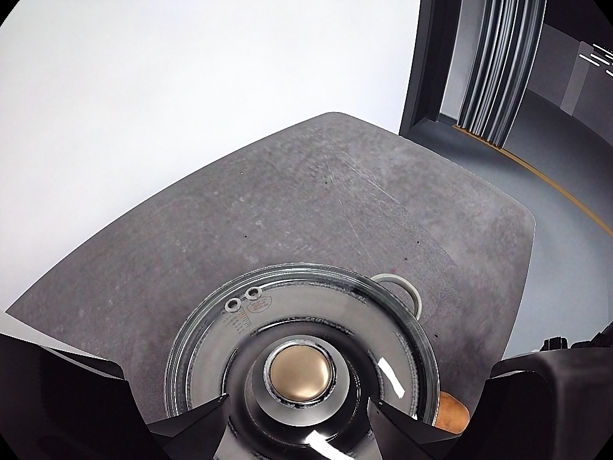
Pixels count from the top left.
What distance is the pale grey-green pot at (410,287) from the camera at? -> About 25.2 centimetres.
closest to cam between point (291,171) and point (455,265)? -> Point (455,265).
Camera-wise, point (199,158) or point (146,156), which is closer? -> Point (146,156).
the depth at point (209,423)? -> About 8.6 centimetres.
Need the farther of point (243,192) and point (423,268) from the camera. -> Point (243,192).
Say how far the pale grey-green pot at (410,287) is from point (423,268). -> About 18.3 centimetres.
